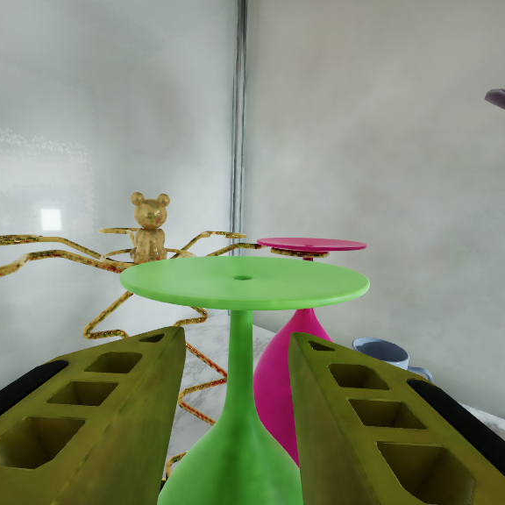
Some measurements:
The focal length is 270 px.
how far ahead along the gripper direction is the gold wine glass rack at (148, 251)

About 90 millimeters.

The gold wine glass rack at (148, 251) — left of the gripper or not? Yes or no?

Yes.

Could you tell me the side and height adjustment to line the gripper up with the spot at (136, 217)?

Left by 74 millimeters, up by 8 millimeters.

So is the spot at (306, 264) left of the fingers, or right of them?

Right.

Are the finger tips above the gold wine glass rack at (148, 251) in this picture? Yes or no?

No.

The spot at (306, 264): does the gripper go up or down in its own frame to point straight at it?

Up.

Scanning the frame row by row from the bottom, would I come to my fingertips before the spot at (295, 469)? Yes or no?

No.

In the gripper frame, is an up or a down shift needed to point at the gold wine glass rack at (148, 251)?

Down.

